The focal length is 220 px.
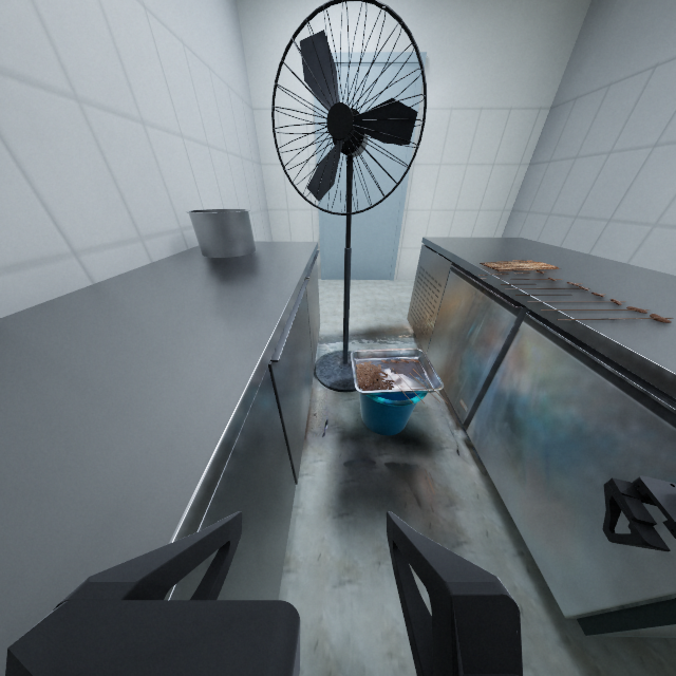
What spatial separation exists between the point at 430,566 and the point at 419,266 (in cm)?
185.1

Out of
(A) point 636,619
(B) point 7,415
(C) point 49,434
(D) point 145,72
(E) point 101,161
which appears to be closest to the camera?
(C) point 49,434

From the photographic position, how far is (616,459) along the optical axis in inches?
19.28

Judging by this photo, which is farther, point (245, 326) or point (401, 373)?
point (401, 373)

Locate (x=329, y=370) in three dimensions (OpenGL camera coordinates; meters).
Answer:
(-0.063, -0.226, -1.533)

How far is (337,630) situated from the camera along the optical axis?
65.2 centimetres

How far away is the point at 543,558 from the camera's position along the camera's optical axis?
663 millimetres

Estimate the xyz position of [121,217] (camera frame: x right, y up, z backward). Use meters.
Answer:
(-0.910, 0.509, -0.921)

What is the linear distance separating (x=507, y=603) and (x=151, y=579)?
112mm

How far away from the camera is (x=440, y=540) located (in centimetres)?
82.0

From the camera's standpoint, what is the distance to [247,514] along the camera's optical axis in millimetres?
385

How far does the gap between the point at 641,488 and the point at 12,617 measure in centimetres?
63.8

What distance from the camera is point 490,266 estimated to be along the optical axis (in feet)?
3.175

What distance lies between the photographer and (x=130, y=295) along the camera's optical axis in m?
0.705

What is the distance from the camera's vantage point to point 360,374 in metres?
1.068

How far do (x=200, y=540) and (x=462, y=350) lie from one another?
122.3cm

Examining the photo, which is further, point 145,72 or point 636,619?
point 145,72
